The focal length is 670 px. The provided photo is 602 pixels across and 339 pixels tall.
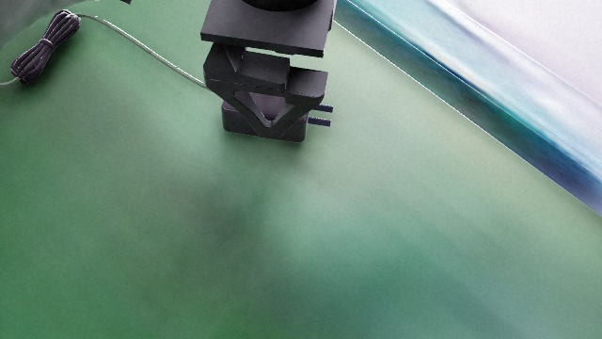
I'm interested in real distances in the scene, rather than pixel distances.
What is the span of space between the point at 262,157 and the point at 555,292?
0.693 feet

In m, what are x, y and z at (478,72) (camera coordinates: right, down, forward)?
(0.135, -0.074, 0.513)

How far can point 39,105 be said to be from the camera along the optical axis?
486 millimetres

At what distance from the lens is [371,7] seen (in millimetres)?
548

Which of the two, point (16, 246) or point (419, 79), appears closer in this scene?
point (16, 246)

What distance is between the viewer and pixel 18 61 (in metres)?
0.49

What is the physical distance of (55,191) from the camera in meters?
0.45

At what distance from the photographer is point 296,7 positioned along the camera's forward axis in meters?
0.36

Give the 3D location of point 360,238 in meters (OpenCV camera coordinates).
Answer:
(0.039, 0.045, 0.440)

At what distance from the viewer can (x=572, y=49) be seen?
533 mm

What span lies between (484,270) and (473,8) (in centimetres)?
23.2

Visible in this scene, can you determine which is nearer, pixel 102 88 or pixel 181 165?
pixel 181 165

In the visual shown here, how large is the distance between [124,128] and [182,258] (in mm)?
112

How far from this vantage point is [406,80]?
1.693 feet

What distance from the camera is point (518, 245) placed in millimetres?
443

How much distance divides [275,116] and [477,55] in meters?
0.17

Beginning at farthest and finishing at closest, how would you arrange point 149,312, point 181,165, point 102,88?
point 102,88
point 181,165
point 149,312
